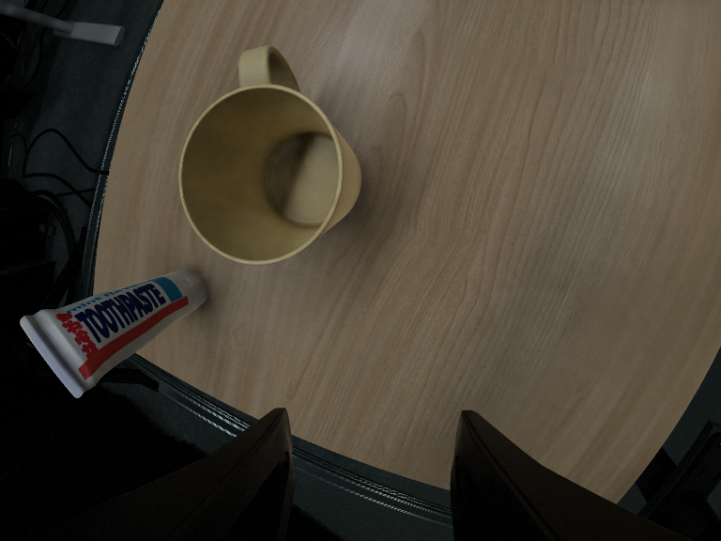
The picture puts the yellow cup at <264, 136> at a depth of 23 centimetres.
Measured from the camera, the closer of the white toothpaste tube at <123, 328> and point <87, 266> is the white toothpaste tube at <123, 328>.
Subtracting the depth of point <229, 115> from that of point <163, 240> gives 12 centimetres.
